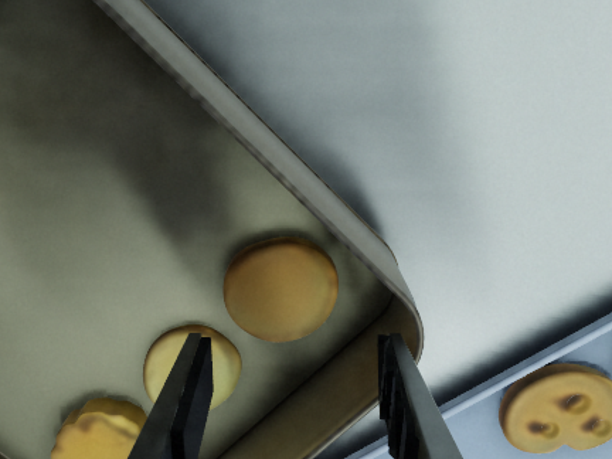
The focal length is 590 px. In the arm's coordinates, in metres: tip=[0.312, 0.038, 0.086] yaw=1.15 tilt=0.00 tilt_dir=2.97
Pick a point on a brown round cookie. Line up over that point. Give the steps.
Brown round cookie: pixel (306, 279)
Where the gripper would land: (294, 305)
Gap right in the image: about 0.004 m
Gap up in the image: about 0.011 m
Image right, in the arm's axes = (cos(yaw), sin(yaw)) = (cos(1.15), sin(1.15)) = (0.408, 0.913)
Image up, in the arm's axes = (-sin(yaw), cos(yaw)) = (-0.913, 0.408)
Move = gap right * image right + gap up * image up = 0.004 * (0.408, 0.913) + 0.011 * (-0.913, 0.408) = (-0.008, 0.008) m
Target = tip + move = (0.312, 0.038) + (-0.008, 0.008) = (0.304, 0.046) m
Length of the move = sqrt((-0.008)^2 + 0.008^2) = 0.011 m
Lined up already (within 0.02 m)? 0.011 < 0.02, so yes
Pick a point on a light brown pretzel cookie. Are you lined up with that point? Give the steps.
Light brown pretzel cookie: pixel (570, 403)
Where the gripper would land: (294, 305)
Gap right in the image: about 0.113 m
Gap up in the image: about -0.044 m
Image right, in the arm's axes = (cos(yaw), sin(yaw)) = (cos(1.15), sin(1.15)) = (0.408, 0.913)
Image up, in the arm's axes = (-sin(yaw), cos(yaw)) = (-0.913, 0.408)
Move = gap right * image right + gap up * image up = 0.113 * (0.408, 0.913) + (-0.044) * (-0.913, 0.408) = (0.086, 0.085) m
Target = tip + move = (0.312, 0.038) + (0.086, 0.085) = (0.398, 0.123) m
Length of the move = sqrt(0.086^2 + 0.085^2) = 0.121 m
Lined up (within 0.02 m)? 0.121 >= 0.02, so no
